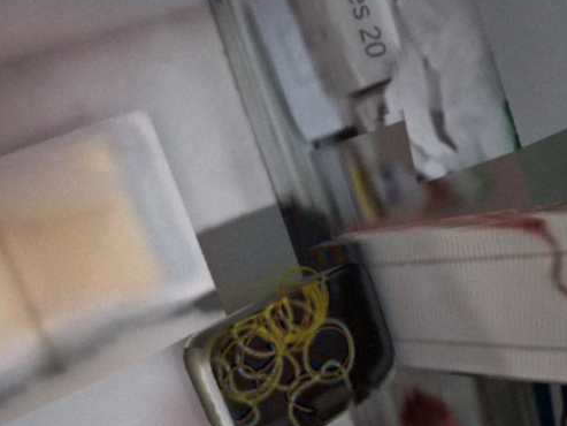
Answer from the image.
<question>Of the two, the surface at (143, 211) and the surface at (530, 101), which one is farther back?
A: the surface at (143, 211)
B: the surface at (530, 101)</question>
<answer>B</answer>
<question>Of the two, the surface at (451, 107) and the surface at (45, 348), which one is farther back?
A: the surface at (45, 348)
B: the surface at (451, 107)</question>
<answer>B</answer>
<question>Work out how far the surface at (99, 245) is from the camera's viewpoint.
A: 214 mm
B: 149 mm
C: 307 mm
D: 440 mm</question>
<answer>C</answer>
<question>depth from camera for the surface at (86, 266)
A: 570 mm
B: 86 mm
C: 161 mm
D: 303 mm</question>
<answer>D</answer>
<question>Calculate the distance from the surface at (143, 211) to the surface at (86, 266).
A: 55 mm
B: 32 mm</question>
<answer>B</answer>
<question>how far away is the surface at (138, 215) from the camera in this shot
A: 96 mm
B: 175 mm
C: 53 mm
D: 317 mm</question>
<answer>D</answer>
